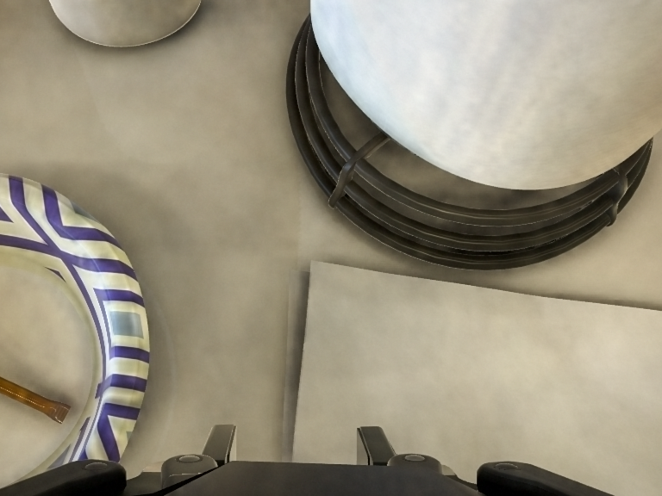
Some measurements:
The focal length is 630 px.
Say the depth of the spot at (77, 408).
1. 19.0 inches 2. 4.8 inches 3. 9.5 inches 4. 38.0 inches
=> 3
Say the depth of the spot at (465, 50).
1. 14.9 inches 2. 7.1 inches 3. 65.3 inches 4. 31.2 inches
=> 2
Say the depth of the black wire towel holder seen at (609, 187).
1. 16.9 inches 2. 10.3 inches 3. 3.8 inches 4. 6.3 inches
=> 2
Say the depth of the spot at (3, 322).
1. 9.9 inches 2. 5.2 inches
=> 1
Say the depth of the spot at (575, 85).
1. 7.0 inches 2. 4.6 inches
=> 1
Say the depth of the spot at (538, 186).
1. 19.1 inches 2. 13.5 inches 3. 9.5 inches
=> 3
